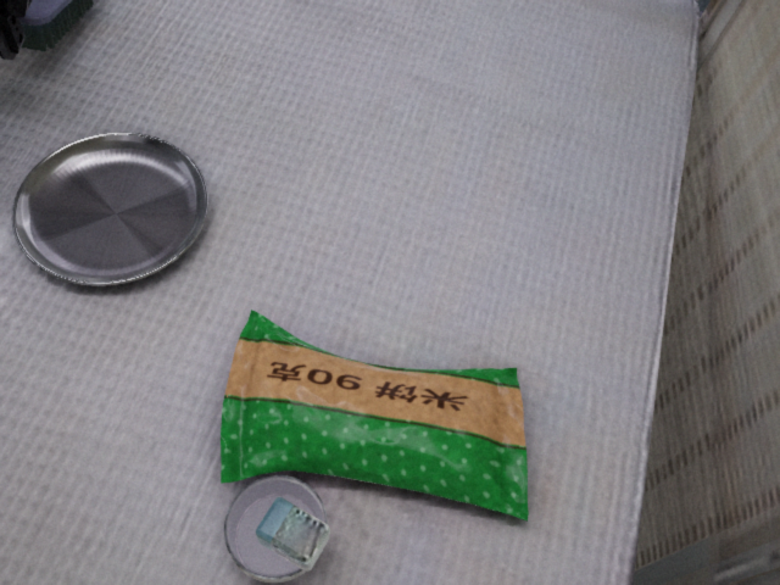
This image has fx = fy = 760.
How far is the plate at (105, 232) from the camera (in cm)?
53.5
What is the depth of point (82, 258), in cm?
54.4
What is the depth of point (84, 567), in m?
0.444
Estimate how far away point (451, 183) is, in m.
0.608
